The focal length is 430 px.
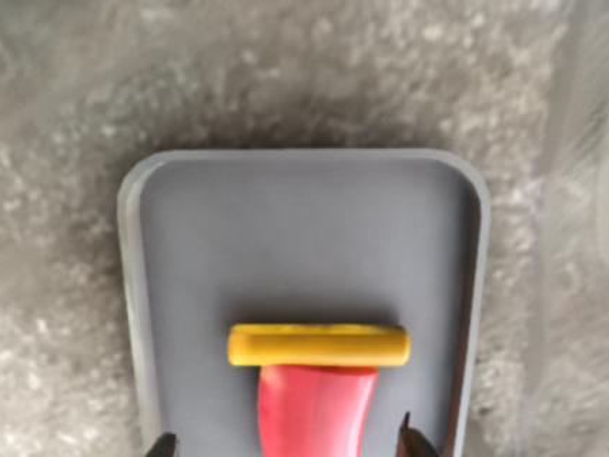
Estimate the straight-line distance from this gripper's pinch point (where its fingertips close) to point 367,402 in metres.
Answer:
0.024

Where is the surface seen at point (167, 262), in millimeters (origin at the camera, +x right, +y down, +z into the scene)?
(-35, 9, 107)

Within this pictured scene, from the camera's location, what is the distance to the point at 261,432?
0.111m

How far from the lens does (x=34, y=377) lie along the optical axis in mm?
123

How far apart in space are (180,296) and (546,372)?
0.105 m

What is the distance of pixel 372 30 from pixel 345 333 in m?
0.072

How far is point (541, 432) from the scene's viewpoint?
129 mm

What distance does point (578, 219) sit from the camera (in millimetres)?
113

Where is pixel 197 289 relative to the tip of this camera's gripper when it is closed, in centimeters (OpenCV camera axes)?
(-2.4, -3.4, 1.4)

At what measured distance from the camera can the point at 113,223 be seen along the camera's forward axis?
0.111 m

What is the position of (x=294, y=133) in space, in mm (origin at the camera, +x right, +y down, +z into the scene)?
(-3, -24, 106)

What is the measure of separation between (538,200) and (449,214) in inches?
1.01

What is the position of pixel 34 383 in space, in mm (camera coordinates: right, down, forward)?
(-80, 46, 124)

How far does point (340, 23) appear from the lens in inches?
3.93

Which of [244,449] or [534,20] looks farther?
[244,449]

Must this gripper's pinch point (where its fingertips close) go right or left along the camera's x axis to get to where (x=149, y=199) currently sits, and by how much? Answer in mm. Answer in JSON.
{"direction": "left", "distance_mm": 35}

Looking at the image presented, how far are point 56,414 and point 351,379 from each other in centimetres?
9.2

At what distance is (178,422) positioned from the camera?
0.392 ft

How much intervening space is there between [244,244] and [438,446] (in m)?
0.080

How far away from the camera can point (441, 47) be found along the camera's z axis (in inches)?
4.00

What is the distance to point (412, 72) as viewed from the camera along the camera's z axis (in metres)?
0.103
